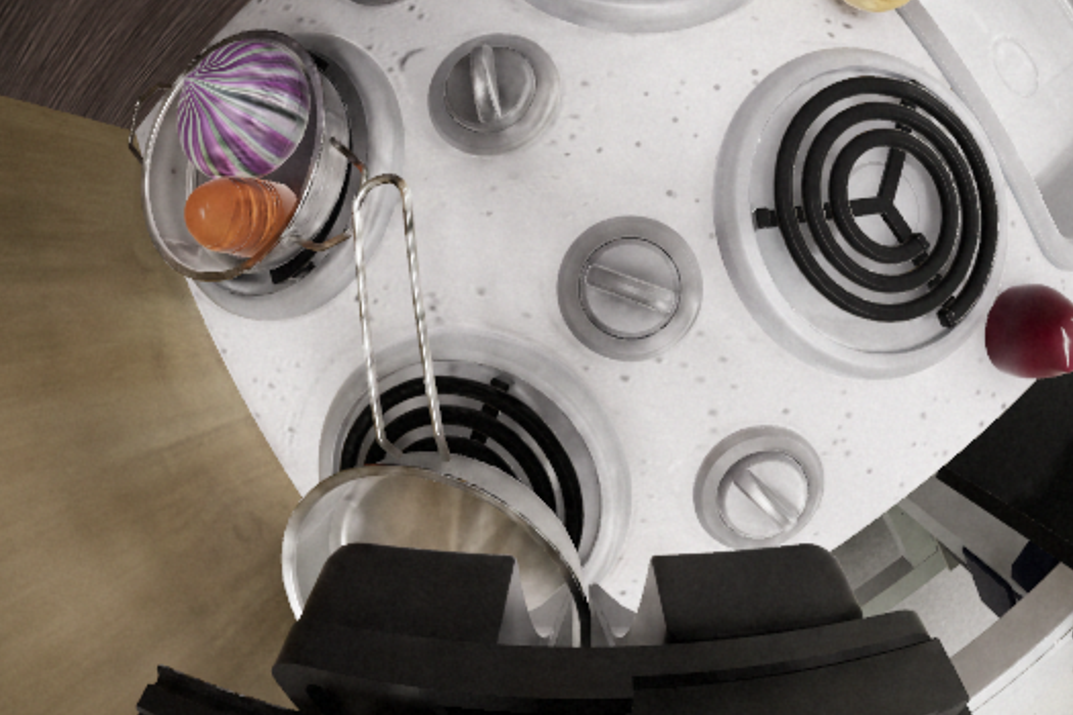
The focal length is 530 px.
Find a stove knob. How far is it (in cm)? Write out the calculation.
Position in the image: (628, 284)
Endpoints: (580, 288), (678, 288)
Span in pixels = 678 - 580 = 98 px
Actual span ≈ 3.4 cm
Depth = focal length · actual span / span in pixels = 530 · 3.4 / 98 = 18.4 cm
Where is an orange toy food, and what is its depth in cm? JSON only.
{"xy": [213, 209], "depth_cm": 12.9}
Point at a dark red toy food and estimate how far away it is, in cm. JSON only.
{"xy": [1051, 346], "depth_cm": 14.6}
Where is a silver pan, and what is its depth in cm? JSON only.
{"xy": [505, 509], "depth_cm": 12.4}
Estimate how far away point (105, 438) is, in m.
0.13
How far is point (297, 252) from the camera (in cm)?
18.0
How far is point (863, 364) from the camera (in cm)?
17.7
